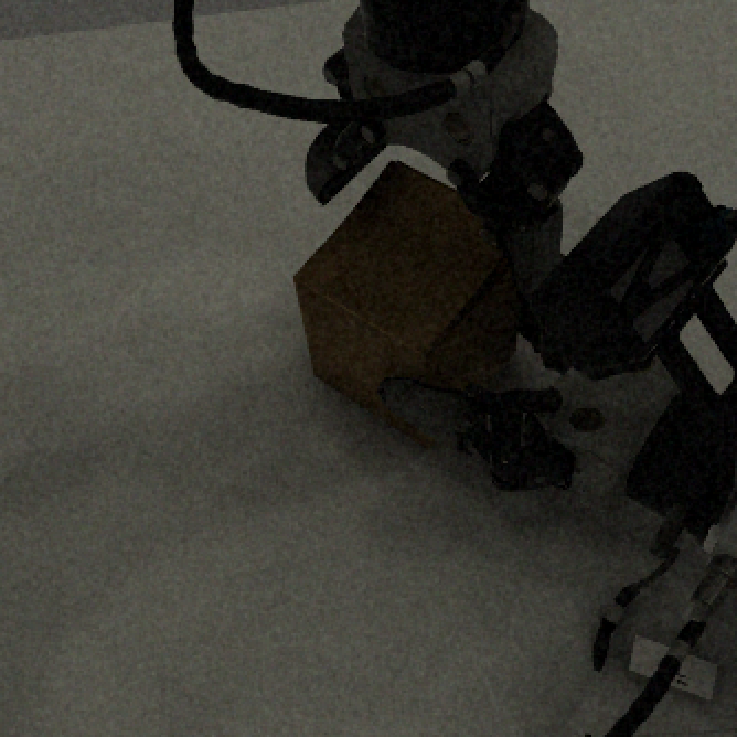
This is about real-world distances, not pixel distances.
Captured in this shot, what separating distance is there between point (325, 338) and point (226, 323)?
0.097m

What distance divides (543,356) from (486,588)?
0.119m

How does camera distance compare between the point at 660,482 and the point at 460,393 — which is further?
the point at 460,393

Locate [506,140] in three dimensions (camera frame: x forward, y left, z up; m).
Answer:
(0.295, -0.049, 0.081)

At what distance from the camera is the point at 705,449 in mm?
313

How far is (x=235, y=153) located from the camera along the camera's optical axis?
58.2cm

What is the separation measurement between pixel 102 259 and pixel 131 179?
78 mm

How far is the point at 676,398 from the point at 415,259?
13.0 cm

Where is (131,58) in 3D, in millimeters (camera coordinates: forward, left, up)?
(667, 195, 253)

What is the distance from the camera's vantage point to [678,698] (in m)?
0.337

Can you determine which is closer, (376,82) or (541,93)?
(541,93)

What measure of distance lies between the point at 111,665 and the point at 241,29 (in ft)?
1.726

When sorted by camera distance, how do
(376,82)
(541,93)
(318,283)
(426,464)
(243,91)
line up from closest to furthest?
(243,91), (541,93), (376,82), (318,283), (426,464)

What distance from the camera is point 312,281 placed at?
0.385 m

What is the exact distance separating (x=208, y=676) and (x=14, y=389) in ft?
0.710

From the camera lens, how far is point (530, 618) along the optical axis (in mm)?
362

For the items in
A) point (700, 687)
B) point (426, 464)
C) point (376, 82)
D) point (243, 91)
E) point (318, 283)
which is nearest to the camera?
point (243, 91)

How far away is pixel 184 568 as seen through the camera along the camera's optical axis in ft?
1.270

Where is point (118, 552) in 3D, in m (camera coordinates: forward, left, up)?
(0.394, 0.127, -0.093)

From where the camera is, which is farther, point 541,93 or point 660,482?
point 660,482

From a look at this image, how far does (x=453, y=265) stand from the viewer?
374 mm

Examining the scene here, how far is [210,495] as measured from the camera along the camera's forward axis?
16.20 inches

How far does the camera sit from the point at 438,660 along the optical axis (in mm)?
352
